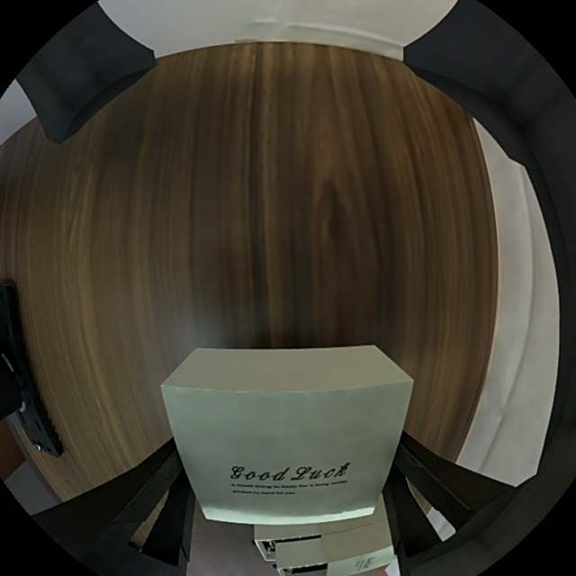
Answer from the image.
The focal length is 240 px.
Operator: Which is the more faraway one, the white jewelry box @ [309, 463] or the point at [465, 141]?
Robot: The point at [465, 141]
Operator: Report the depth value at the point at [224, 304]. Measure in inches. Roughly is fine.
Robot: 6 inches
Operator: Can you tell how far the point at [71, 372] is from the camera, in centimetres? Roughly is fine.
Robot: 14 centimetres
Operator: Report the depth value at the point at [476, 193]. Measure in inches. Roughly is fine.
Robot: 6 inches
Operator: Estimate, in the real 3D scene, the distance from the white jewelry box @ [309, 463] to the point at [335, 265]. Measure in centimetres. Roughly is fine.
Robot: 11 centimetres
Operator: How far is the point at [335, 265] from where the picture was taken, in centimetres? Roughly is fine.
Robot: 15 centimetres
